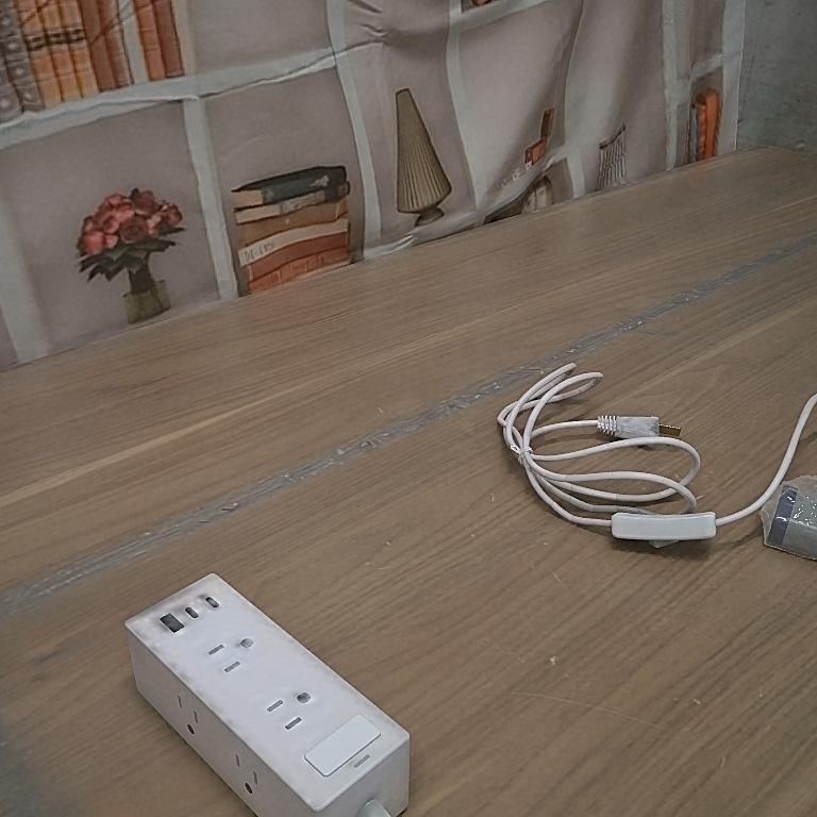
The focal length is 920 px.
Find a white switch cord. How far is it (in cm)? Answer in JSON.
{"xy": [633, 529], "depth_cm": 55.2}
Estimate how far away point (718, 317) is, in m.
0.853
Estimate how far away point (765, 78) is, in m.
1.347
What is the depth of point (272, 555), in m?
0.556
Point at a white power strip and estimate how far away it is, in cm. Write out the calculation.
Location: (233, 671)
Opposite edges: (217, 774), (314, 655)
Size in the image = √((314 - 217)² + (774 - 655)²) = 154 px
Physical size ≈ 6.8 cm
Depth = focal length · physical size / size in the image = 920 · 6.8 / 154 = 40.6 cm
